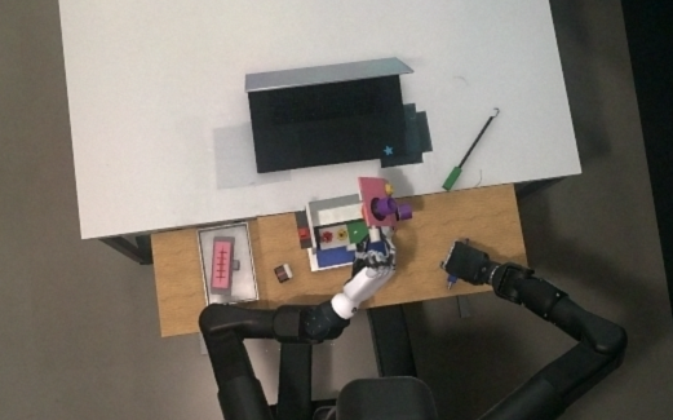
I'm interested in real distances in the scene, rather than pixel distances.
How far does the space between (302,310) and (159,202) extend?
1.663 feet

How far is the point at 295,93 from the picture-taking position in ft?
6.702

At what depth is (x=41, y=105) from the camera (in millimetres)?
2783

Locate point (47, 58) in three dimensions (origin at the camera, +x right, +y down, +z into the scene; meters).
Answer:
(-0.977, -0.510, 2.812)

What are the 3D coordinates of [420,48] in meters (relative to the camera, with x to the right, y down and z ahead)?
(0.210, -0.403, 2.092)

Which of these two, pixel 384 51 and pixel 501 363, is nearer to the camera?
pixel 384 51

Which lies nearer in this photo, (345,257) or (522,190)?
(345,257)

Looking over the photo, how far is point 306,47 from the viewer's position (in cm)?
208.0

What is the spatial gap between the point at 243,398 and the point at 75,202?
1.384 metres

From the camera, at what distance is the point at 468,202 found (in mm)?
2028

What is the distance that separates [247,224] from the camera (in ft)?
6.601

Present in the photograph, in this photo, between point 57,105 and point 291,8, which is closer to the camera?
point 291,8

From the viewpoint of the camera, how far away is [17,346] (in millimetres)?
2641

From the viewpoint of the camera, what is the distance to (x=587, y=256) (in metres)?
2.771

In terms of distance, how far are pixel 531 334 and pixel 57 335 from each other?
1530 mm

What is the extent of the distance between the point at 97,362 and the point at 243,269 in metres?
0.902

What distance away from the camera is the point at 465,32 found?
6.905 feet

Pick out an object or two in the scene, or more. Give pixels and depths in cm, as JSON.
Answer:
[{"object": "laptop", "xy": [353, 128], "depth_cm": 203.3}]
